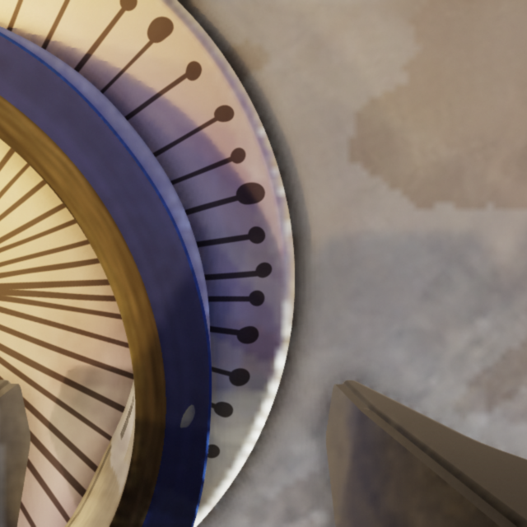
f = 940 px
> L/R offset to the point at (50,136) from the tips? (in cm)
left by 1.3
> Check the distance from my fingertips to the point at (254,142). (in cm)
3.6
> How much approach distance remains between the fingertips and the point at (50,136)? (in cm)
0.7
